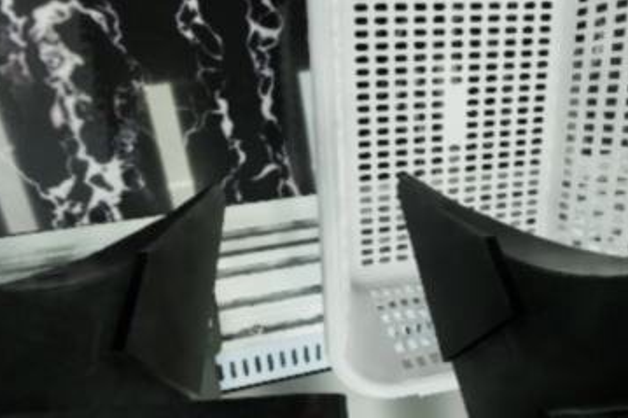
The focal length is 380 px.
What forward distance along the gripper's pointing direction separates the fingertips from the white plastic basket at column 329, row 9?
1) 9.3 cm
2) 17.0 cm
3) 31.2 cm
1) 9.3 cm
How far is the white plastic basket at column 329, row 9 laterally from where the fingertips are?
1.0 cm to the right
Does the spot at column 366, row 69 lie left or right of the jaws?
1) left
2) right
2) right
